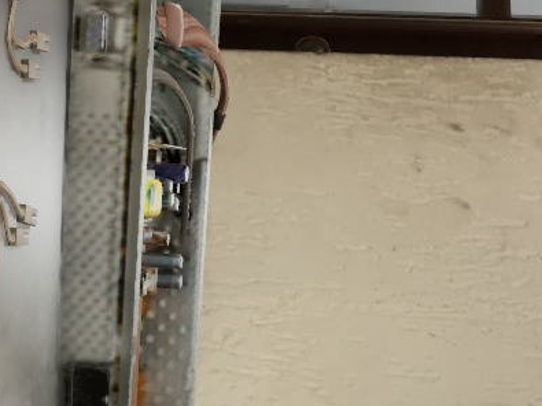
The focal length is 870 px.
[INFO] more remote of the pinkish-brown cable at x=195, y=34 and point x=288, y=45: point x=288, y=45
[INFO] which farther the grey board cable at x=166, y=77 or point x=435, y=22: point x=435, y=22
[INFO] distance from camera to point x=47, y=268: 35 cm
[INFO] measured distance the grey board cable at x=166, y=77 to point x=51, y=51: 11 cm
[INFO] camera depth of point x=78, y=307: 37 cm
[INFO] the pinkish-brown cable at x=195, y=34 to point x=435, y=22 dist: 66 cm
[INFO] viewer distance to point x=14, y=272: 31 cm
